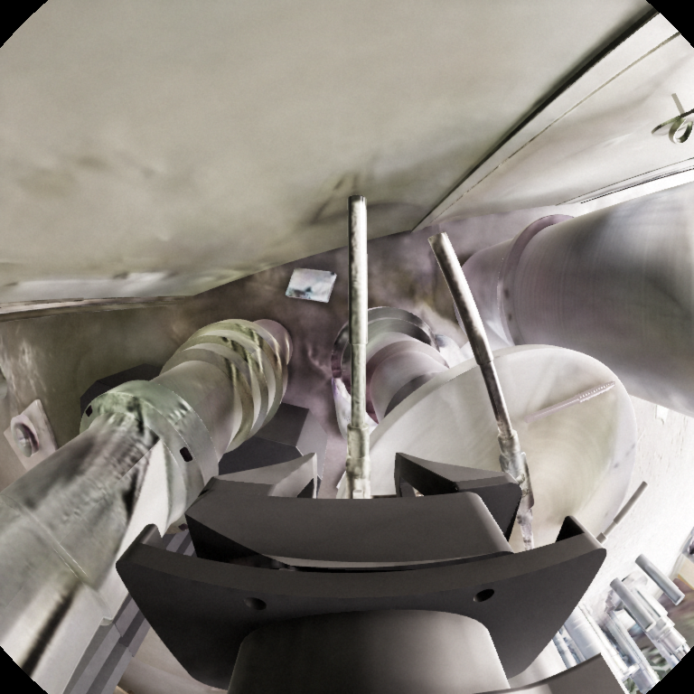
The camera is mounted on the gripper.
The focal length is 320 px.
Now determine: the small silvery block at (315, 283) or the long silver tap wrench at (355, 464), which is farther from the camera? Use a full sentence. Between the small silvery block at (315, 283) and the long silver tap wrench at (355, 464), the greater distance from the camera belongs to the small silvery block.
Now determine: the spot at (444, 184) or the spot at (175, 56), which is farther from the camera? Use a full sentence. Between the spot at (444, 184) and the spot at (175, 56), the greater distance from the camera belongs to the spot at (444, 184).
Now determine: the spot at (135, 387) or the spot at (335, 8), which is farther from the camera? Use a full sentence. Between the spot at (135, 387) and the spot at (335, 8), the greater distance from the camera belongs to the spot at (135, 387).
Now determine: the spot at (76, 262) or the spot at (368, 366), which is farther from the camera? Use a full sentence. Between the spot at (76, 262) and the spot at (368, 366), the greater distance from the camera belongs to the spot at (368, 366).
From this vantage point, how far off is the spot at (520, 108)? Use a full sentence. In camera coordinates, the spot at (520, 108) has a depth of 0.172 m.
